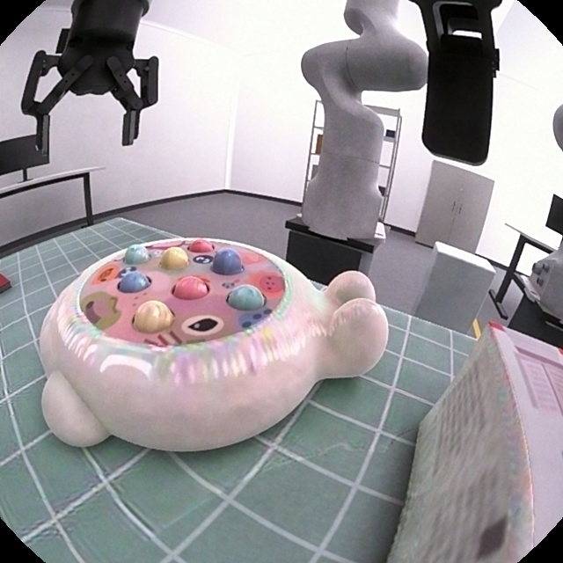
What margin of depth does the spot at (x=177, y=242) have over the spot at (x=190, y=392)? ~12.3 centimetres
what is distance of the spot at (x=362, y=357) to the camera ~13.1 centimetres
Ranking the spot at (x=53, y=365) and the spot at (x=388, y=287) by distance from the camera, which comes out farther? the spot at (x=388, y=287)
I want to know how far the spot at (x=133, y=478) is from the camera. ~8.0 centimetres
